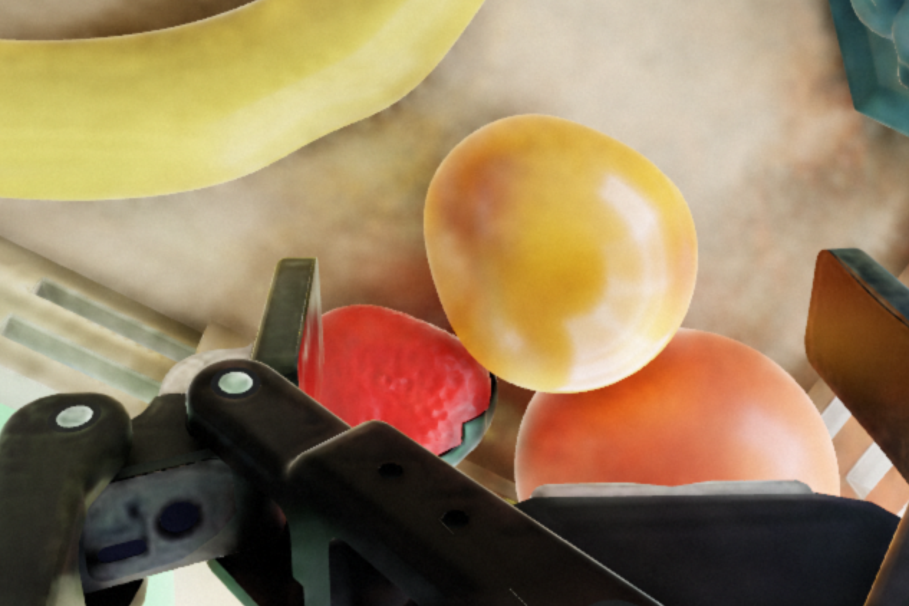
Operator: Could you tell me the width of the toy peach at 608,269?
(A) 8.4 centimetres
(B) 5.7 centimetres
(C) 12.3 centimetres
Robot: (B) 5.7 centimetres
Operator: How far off is the yellow banana at 346,53 from whoever took this picture?
(A) 1.9 centimetres
(B) 4.1 centimetres
(C) 18.9 centimetres
(D) 8.8 centimetres
Robot: (C) 18.9 centimetres
